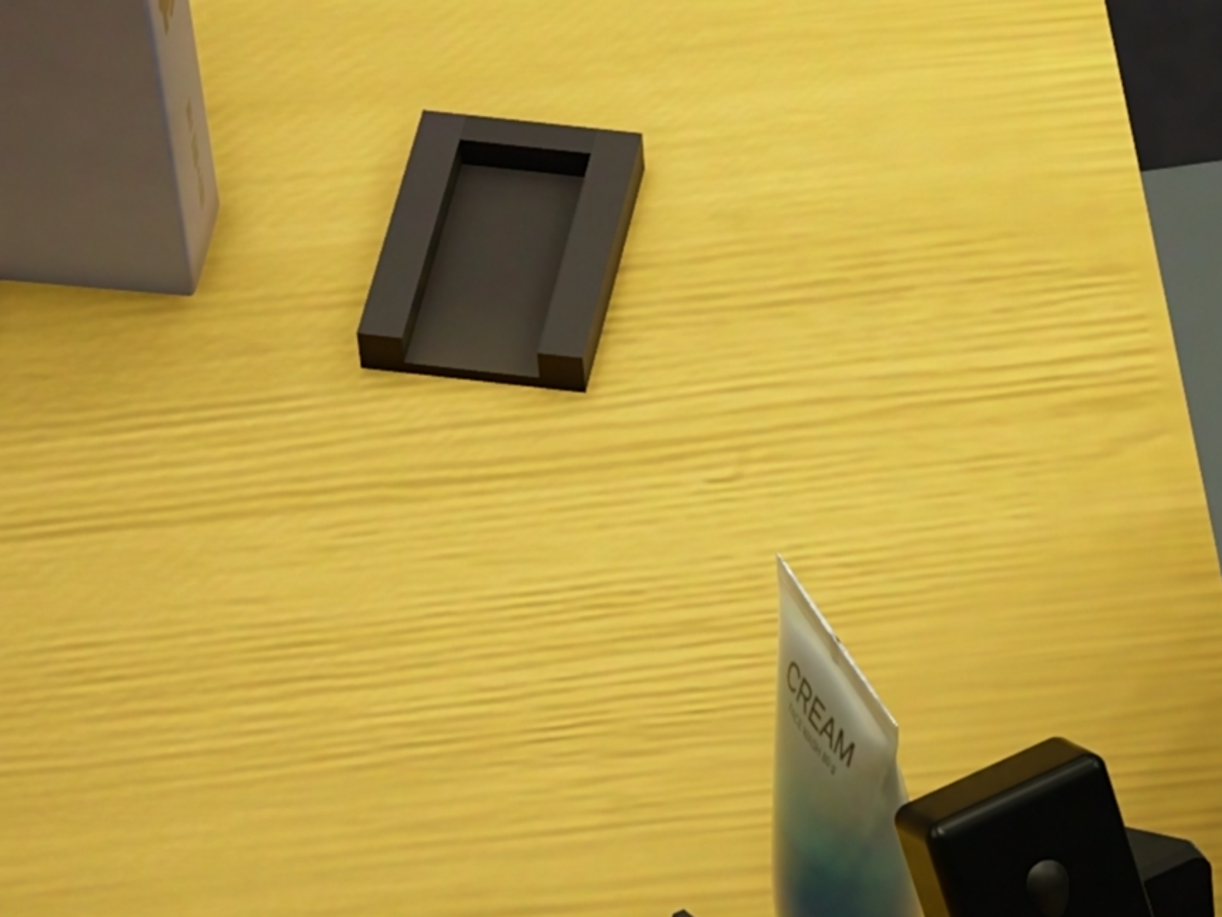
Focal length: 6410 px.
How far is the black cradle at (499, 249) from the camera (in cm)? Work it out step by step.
Real size ≈ 5.9 cm
Endpoints: (390, 221), (614, 280)
Size in the image = sqrt((614 - 390)^2 + (280 - 221)^2) = 232 px
Distance = focal length * real size / size in the image = 6410 * 5.9 / 232 = 163.0 cm
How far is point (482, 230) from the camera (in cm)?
161.6
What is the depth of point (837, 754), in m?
1.371
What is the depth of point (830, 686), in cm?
136.8
